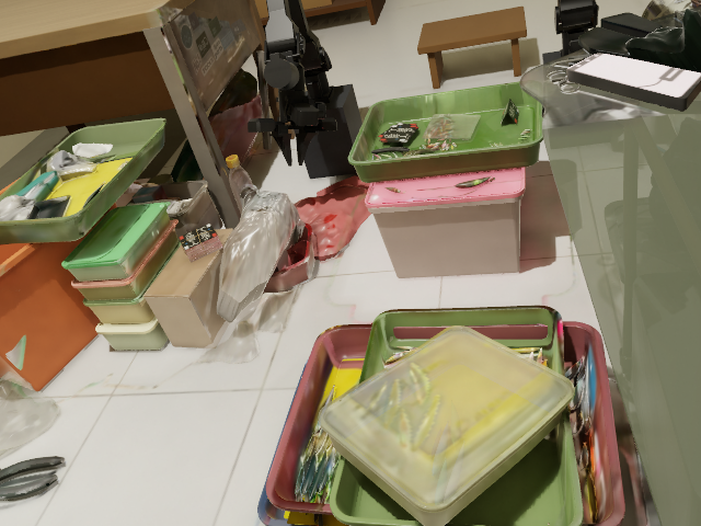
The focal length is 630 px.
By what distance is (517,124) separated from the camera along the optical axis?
123.9cm

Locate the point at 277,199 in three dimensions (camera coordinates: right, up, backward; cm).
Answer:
(-14.7, 12.8, -128.1)

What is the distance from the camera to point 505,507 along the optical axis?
69.1cm

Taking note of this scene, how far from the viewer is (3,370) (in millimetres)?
1255

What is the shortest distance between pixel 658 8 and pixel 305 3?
1.629 m

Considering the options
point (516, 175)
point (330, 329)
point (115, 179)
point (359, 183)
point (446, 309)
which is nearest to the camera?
point (446, 309)

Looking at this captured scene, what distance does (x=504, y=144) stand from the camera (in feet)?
3.904

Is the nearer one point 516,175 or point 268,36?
point 516,175

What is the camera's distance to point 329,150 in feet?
5.305

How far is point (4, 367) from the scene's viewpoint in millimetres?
1229

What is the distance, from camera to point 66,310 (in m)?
1.274

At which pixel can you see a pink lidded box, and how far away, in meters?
(445, 184), 1.136 meters

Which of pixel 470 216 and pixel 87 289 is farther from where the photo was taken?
pixel 87 289

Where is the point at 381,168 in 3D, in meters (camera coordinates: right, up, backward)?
(0.058, 0.176, -1.166)

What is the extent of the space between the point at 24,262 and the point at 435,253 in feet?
2.483

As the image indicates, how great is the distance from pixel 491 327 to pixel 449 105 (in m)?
0.596

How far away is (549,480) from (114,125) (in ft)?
3.832

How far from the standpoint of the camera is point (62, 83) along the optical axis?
1388mm
